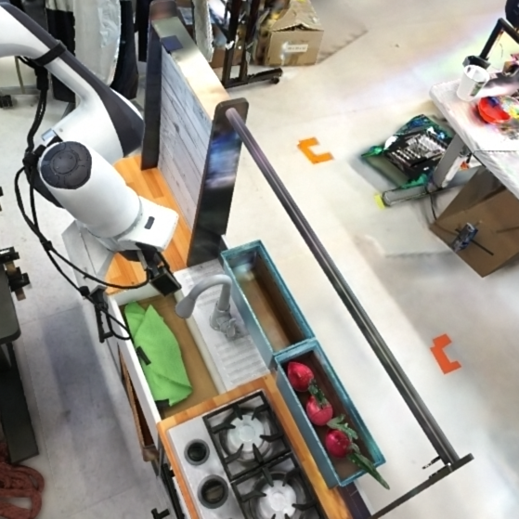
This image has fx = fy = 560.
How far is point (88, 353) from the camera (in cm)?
178.3
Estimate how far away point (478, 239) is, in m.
2.313
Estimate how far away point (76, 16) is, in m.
1.649
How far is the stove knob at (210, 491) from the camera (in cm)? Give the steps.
True size ~ 4.4 cm
Opposite edges: (201, 491), (224, 491)
Apparent size = 224 - 201 = 23 px
Distance = focal length * true size / apparent size = 560 * 4.4 / 23 = 107.1 cm
